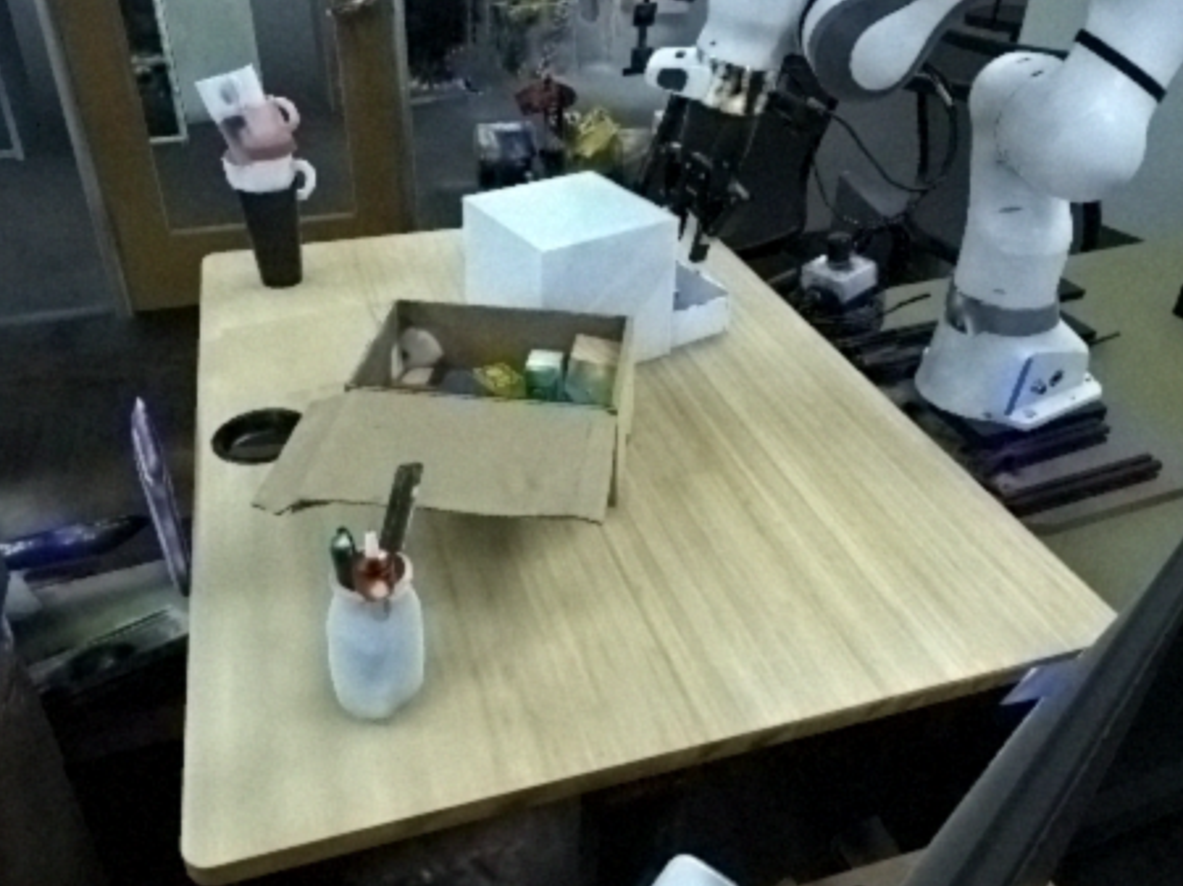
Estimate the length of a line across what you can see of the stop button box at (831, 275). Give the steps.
Actual span: about 9.2 cm
Opposite edges: (815, 259), (860, 304)
Span in pixels = sqrt((860 - 815)^2 + (304 - 259)^2) = 64 px
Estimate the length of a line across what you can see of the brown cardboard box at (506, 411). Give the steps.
Actual span: about 27.9 cm
Opposite edges: (308, 407), (633, 415)
Span in pixels = sqrt((633 - 308)^2 + (415 - 407)^2) = 325 px
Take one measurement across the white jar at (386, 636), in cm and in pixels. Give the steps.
Actual span: about 6.1 cm
Opposite edges: (328, 641), (423, 633)
Span in pixels = sqrt((423 - 328)^2 + (641 - 633)^2) = 95 px
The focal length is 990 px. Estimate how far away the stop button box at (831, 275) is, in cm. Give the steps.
Distance from the camera = focal length * actual span / span in pixels = 990 * 9.2 / 64 = 142.3 cm
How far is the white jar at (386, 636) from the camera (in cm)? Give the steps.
Distance from the camera = focal length * actual span / span in pixels = 990 * 6.1 / 95 = 63.6 cm
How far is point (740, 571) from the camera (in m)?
0.80
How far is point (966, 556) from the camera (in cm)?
81.6
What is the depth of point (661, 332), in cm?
106.5
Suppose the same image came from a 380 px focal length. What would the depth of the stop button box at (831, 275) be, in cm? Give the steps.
Distance from the camera = focal length * actual span / span in pixels = 380 * 9.2 / 64 = 54.6 cm
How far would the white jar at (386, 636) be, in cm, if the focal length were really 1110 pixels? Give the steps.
Distance from the camera = focal length * actual span / span in pixels = 1110 * 6.1 / 95 = 71.3 cm
